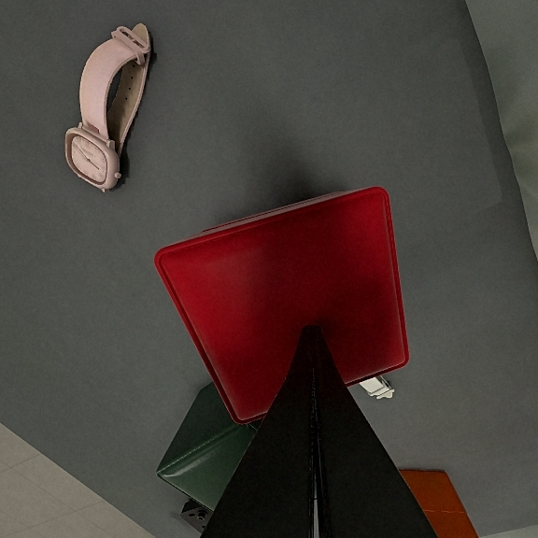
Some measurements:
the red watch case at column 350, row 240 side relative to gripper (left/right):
Right.
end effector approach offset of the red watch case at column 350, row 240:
2.0 cm.
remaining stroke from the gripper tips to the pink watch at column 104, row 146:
9.8 cm.
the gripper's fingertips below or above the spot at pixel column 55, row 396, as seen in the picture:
Above.
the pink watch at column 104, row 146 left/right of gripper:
Left.
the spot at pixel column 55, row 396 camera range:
25.1 cm.
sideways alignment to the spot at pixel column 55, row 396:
Left by 28.7 cm.
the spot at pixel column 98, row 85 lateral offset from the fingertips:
Left by 12.7 cm.
